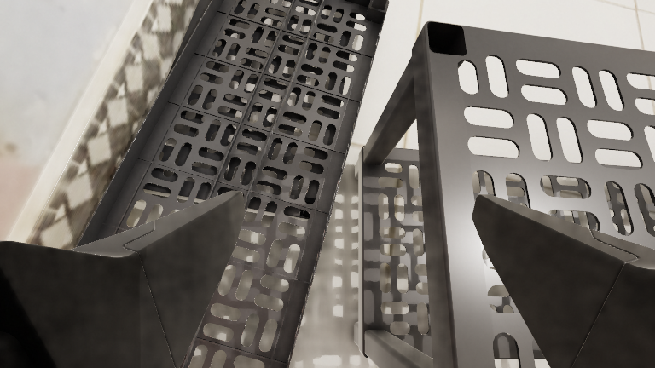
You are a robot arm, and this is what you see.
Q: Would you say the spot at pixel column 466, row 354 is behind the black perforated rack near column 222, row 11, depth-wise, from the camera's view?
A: nope
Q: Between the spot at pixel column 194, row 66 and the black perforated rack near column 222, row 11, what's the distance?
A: roughly 9.3 cm
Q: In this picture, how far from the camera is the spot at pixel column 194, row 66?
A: roughly 36.3 cm
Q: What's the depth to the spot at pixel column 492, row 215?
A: roughly 9.5 cm
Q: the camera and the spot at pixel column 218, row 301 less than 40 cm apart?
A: yep
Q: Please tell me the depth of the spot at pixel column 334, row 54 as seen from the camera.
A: roughly 39.1 cm
